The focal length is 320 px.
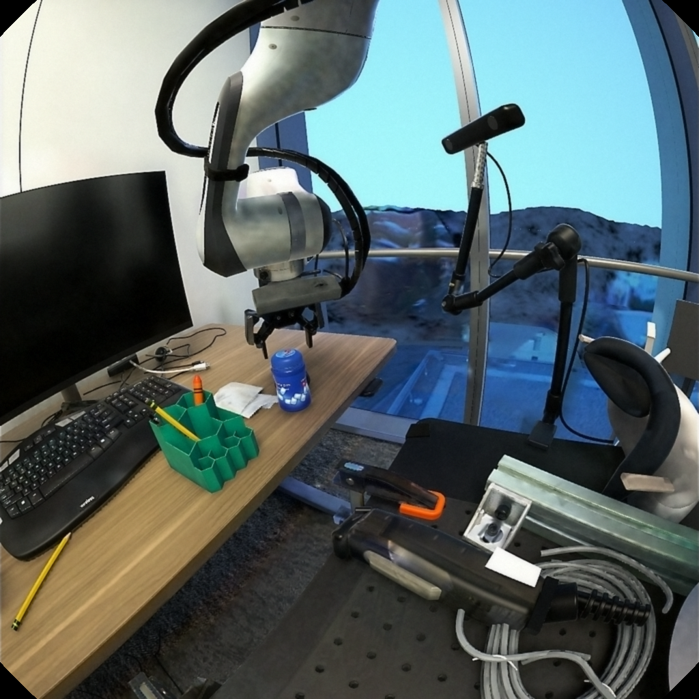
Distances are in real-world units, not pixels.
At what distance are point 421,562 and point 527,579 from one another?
0.073 m

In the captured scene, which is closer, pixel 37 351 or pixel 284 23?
pixel 284 23

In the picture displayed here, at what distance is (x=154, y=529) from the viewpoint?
0.308 m

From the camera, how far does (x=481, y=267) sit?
1.040 m

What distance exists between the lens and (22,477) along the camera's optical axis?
0.970 ft

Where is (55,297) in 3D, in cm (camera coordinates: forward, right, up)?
(45.4, -59.1, 10.5)

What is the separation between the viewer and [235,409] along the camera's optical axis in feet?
1.806

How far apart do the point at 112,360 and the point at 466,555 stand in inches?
29.29

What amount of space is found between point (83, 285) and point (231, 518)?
1.843ft

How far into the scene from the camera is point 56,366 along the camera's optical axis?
46.9cm

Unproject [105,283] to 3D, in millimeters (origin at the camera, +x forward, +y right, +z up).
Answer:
(553, -531, 143)

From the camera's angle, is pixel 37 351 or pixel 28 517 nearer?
pixel 28 517

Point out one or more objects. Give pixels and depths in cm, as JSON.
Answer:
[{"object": "black handheld controller", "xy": [439, 553], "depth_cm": 18.0}, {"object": "blue gum bottle", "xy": [292, 381], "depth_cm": 51.8}]

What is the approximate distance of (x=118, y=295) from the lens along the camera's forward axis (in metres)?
0.586

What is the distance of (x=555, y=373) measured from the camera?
344 millimetres

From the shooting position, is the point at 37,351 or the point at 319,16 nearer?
the point at 319,16

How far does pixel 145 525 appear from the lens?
31.2 cm

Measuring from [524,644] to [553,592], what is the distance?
50 mm
